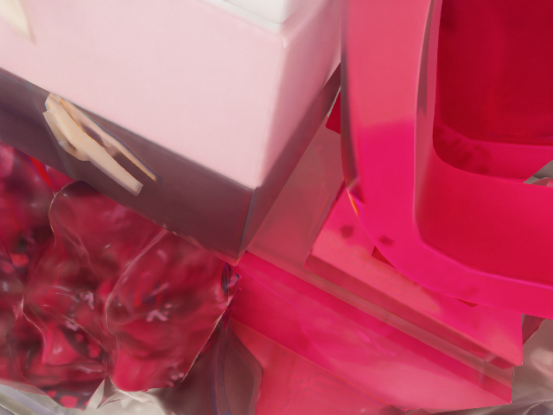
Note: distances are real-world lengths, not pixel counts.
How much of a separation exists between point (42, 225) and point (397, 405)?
36.8cm

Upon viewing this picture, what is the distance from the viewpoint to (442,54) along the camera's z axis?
260 mm

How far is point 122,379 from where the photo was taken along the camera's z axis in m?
0.237

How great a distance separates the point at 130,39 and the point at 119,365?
0.225 metres

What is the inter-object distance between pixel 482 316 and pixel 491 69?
18.2 centimetres

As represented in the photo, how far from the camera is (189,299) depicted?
9.24 inches

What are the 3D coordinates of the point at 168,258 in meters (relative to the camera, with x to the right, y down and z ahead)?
(-0.075, 0.035, 0.235)

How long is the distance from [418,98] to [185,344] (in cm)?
22.1

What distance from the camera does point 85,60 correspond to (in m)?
0.132

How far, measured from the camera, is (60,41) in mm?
130

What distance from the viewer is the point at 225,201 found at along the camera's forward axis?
0.184 meters

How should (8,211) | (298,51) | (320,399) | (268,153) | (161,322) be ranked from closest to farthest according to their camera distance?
(298,51) → (268,153) → (161,322) → (8,211) → (320,399)

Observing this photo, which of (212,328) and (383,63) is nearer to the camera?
(383,63)

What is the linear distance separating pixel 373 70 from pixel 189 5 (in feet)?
0.230

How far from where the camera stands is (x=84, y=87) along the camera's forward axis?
0.145 m

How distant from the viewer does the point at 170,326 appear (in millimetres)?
233

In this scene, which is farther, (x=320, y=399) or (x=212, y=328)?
(x=320, y=399)

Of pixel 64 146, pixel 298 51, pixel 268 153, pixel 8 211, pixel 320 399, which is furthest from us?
pixel 320 399

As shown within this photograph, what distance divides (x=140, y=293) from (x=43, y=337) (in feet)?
0.515

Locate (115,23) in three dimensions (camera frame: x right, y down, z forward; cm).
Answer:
(-5.4, -6.1, 11.2)

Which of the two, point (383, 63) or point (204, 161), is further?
point (204, 161)

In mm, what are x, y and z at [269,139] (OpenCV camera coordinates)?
(-3, -26, 130)

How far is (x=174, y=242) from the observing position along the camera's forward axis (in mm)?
240
